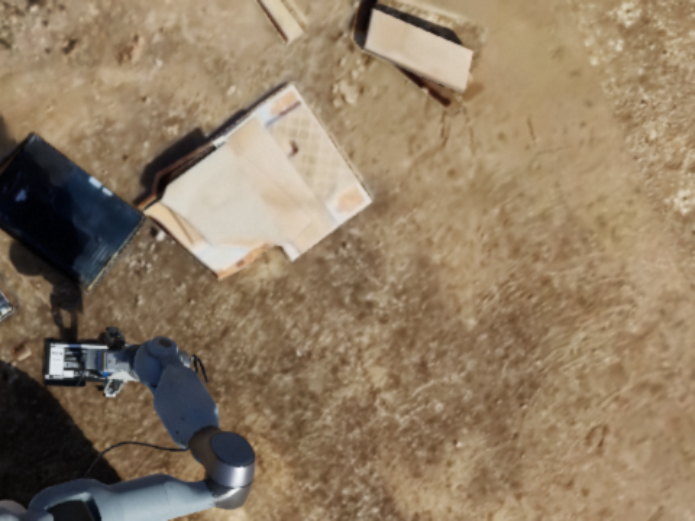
What is the distance between the camera and the beige cardboard panel at (259, 141)? A rough figure will do.
3.9 m.
What is the distance between the camera and the dark laptop cover at (65, 198)? A rough figure will do.
3.9 m.
What is the distance between the camera and point (102, 239)? A rough figure will do.
3.9 m.
What is the distance between the camera and the cardboard sheet at (186, 236)? A rough figure will do.
3.9 m.
What is the distance between the camera and point (513, 209)? A rough figure will do.
4.0 m.
What is the distance between the camera and the brown strip at (445, 100)? A rough figure will do.
4.0 m.
